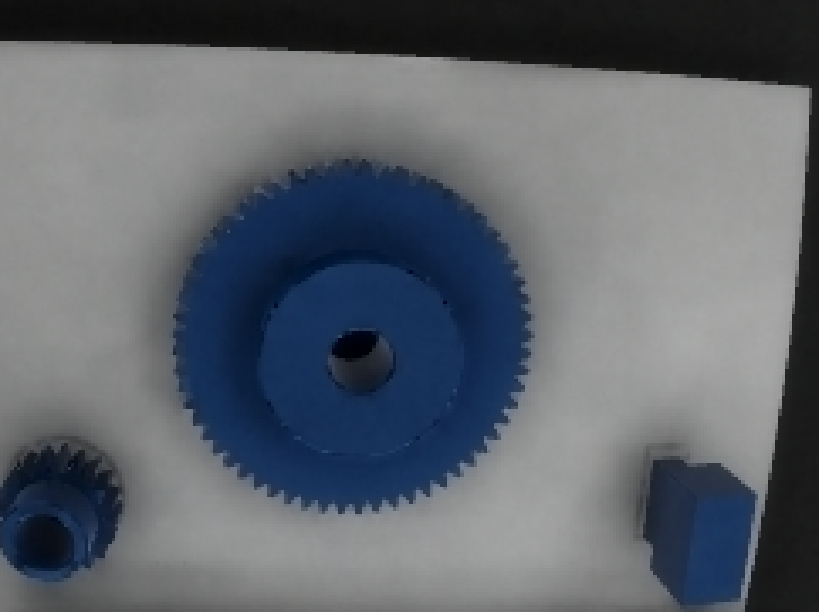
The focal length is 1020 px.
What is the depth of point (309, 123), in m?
0.179
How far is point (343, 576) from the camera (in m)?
0.186
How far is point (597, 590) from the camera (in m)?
0.188
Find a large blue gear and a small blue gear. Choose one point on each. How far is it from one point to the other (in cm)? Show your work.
Large blue gear: pixel (373, 431), depth ≈ 16.3 cm
Small blue gear: pixel (82, 495), depth ≈ 17.3 cm
Difference across the image ≈ 5.2 cm
Depth difference = 17.3 - 16.3 = 1.0 cm
Straight-line distance = sqrt(difference across the image^2 + depth difference^2) = sqrt(5.2^2 + 1.0^2) = 5.3 cm
